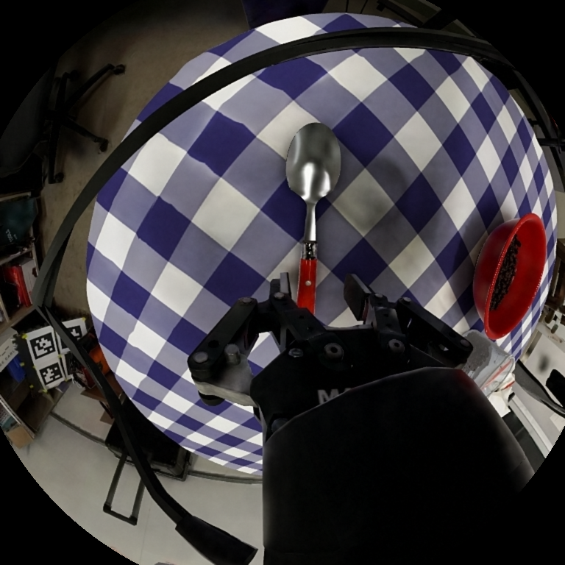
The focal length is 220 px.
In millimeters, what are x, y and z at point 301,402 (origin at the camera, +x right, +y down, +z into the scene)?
(6, 38, 62)

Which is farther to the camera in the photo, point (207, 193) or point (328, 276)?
point (328, 276)

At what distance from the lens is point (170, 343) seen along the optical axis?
0.700 ft

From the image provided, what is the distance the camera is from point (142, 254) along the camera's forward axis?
0.172m

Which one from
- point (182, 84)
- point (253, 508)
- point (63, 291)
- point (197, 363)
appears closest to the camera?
point (197, 363)

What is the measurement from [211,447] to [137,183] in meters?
0.441

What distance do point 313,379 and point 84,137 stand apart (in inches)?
55.20

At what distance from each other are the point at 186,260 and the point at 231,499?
131.9cm

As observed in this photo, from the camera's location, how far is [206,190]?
6.12 inches

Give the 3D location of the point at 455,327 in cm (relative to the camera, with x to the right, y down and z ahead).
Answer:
(23.9, 6.2, 23.0)

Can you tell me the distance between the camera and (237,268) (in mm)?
183

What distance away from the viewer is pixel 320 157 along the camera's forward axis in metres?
0.143

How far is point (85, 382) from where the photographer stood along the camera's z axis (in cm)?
79.0

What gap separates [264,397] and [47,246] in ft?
5.597

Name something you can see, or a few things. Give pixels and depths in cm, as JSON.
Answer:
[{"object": "spoon", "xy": [303, 167], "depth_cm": 14.9}, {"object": "red bowl", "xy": [524, 270], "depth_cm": 17.2}, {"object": "desk chair", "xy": [59, 179], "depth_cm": 62.2}]

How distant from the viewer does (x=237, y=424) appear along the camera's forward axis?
281mm

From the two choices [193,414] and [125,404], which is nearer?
[193,414]

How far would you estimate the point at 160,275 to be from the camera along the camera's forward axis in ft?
0.595
